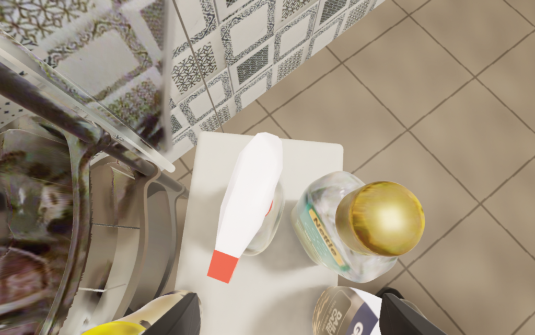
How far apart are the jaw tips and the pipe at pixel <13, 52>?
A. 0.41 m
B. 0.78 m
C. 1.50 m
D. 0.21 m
A.

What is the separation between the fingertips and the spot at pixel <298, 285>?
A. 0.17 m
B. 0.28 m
B.

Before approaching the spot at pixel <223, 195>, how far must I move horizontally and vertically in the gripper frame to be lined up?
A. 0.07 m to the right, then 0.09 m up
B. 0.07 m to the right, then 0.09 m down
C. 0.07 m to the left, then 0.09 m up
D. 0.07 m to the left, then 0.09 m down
D.

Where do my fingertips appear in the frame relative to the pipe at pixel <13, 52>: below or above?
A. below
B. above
A.

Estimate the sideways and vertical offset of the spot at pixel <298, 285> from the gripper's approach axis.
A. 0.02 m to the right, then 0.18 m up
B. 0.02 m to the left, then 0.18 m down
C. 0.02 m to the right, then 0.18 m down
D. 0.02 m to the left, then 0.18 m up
C.

